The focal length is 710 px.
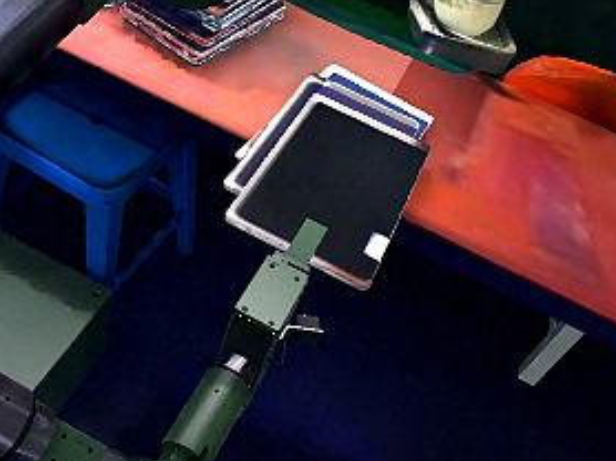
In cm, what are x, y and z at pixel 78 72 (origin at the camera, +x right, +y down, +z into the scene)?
(-33.7, -23.2, 100.8)

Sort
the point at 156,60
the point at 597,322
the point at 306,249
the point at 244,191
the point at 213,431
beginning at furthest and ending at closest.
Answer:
1. the point at 156,60
2. the point at 597,322
3. the point at 244,191
4. the point at 306,249
5. the point at 213,431

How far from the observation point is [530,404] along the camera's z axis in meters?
1.65

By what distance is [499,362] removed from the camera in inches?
67.23

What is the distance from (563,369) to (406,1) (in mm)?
964

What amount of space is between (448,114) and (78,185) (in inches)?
24.24

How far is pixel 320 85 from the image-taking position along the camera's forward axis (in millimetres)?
1041

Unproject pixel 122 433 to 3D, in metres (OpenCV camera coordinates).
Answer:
(-0.351, 0.381, 1.354)

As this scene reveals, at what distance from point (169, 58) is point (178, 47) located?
25 mm

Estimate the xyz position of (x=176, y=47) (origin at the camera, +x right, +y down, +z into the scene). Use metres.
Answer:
(-0.194, -0.269, 1.015)

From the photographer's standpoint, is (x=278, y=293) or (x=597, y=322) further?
(x=597, y=322)

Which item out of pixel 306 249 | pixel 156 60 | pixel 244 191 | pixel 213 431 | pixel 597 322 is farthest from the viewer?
pixel 156 60

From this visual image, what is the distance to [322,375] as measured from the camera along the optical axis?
1553mm

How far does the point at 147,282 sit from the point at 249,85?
69.7 cm

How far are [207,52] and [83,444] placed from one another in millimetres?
628

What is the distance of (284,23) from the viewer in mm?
1173

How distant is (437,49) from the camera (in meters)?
1.22

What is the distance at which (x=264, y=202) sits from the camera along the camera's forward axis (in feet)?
2.75

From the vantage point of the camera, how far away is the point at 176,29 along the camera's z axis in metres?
1.00

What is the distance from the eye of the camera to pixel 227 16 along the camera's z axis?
3.272ft

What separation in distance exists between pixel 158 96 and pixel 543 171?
0.59 meters
